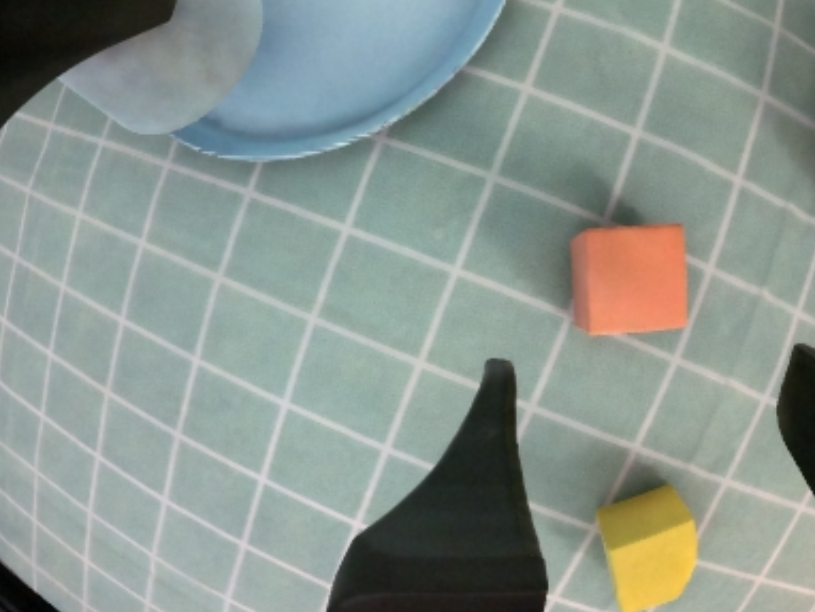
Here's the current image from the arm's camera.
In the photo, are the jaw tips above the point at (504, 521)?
yes
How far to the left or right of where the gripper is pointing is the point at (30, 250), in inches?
left 11.0
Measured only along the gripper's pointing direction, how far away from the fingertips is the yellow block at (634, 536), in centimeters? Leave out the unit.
1.8
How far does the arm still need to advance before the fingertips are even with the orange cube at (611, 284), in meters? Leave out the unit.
0.051
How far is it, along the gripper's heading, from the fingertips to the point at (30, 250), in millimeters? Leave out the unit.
110
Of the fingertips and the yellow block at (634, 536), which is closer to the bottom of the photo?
the yellow block at (634, 536)
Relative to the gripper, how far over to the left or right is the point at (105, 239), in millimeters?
left 218
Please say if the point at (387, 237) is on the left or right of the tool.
left
